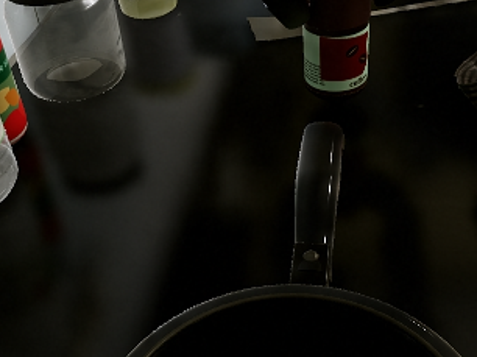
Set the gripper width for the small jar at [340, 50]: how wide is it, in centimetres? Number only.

5.1

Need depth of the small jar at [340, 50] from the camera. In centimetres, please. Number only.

54.3

